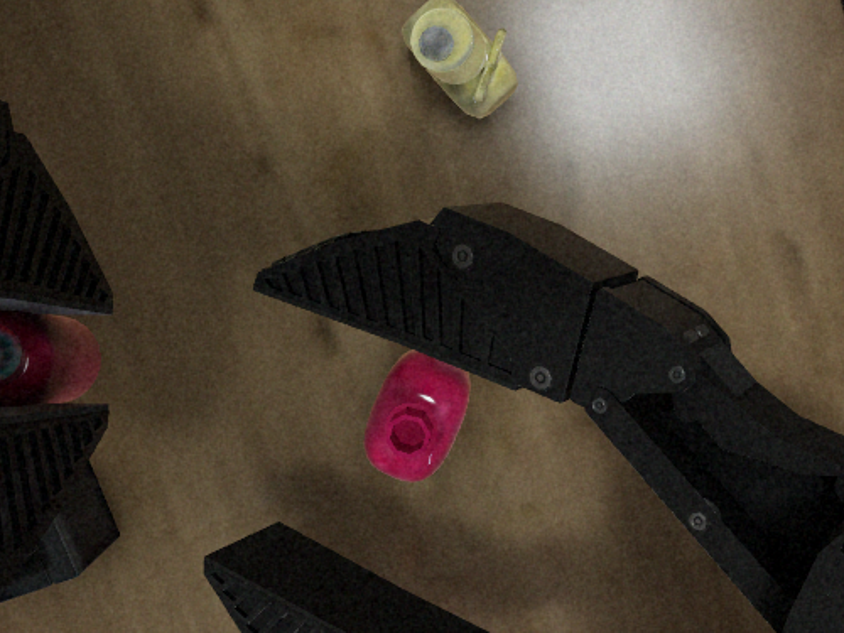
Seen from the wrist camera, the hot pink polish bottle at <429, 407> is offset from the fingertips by 61mm to the right.
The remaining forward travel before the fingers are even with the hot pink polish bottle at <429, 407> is 133mm.
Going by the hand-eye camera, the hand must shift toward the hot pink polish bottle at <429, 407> down.
